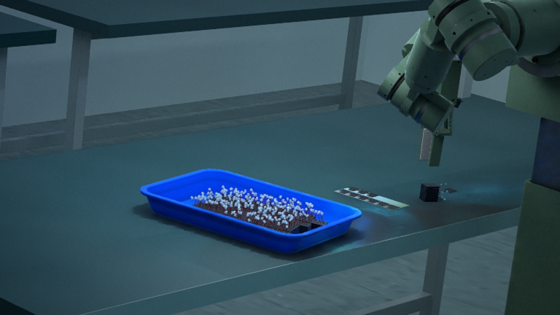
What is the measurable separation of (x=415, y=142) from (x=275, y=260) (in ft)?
3.44

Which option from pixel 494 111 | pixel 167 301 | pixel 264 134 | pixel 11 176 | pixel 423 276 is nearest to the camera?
pixel 167 301

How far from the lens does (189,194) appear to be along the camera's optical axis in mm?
3367

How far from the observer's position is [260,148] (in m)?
3.82

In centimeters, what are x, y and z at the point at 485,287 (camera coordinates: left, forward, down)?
(-65.1, 541.8, 41.3)

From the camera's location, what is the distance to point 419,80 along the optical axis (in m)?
3.12

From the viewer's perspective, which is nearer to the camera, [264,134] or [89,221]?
[89,221]

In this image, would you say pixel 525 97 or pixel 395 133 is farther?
pixel 395 133

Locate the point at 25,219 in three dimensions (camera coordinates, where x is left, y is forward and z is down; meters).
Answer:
(0.467, 3.131, 0.113)

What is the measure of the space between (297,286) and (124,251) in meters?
2.25

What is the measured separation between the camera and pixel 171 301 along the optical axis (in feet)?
9.33

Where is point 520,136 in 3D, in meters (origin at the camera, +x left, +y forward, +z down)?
(-0.594, 4.213, -0.051)

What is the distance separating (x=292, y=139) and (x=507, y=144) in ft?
1.82

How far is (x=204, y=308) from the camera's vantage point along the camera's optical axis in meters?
4.94

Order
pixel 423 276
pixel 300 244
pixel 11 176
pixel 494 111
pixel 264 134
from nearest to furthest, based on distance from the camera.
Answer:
pixel 300 244 → pixel 11 176 → pixel 264 134 → pixel 494 111 → pixel 423 276

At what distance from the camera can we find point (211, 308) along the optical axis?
4.95 metres

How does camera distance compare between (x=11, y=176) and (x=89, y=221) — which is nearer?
(x=89, y=221)

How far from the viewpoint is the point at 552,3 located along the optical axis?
10.034ft

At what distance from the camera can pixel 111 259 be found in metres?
2.97

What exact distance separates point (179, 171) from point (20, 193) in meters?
0.40

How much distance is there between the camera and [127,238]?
309.2 cm

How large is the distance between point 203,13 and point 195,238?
229.7 centimetres

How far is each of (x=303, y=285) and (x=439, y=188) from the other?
64.48 inches
